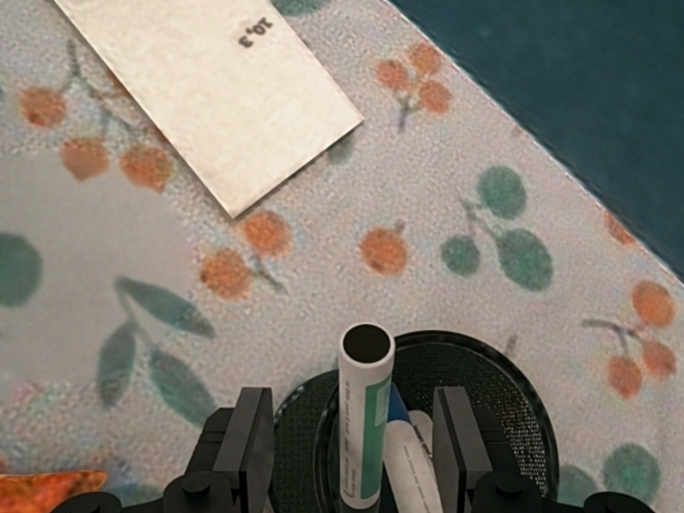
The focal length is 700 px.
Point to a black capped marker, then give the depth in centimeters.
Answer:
(361, 430), 21.9 centimeters

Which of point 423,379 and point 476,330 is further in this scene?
point 476,330

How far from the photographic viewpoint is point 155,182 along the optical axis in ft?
1.067

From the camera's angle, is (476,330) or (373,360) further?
(476,330)

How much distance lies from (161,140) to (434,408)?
21.5cm

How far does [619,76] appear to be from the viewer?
435 millimetres

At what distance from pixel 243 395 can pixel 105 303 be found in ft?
0.535

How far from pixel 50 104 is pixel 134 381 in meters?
0.132

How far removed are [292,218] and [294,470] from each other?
13.0cm

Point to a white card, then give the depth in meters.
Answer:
(163,20), 0.344 meters

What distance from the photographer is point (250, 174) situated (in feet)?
1.101

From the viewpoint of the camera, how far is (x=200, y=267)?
321 mm

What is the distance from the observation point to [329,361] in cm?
32.8

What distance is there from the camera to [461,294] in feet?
1.176

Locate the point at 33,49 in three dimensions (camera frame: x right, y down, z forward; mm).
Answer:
(-141, -95, 325)

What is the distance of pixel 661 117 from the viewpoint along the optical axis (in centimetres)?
43.7

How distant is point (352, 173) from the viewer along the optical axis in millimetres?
358

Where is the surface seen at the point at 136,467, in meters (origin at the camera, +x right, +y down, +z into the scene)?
(-0.086, 0.088, 0.290)

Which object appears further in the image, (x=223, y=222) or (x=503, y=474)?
(x=223, y=222)
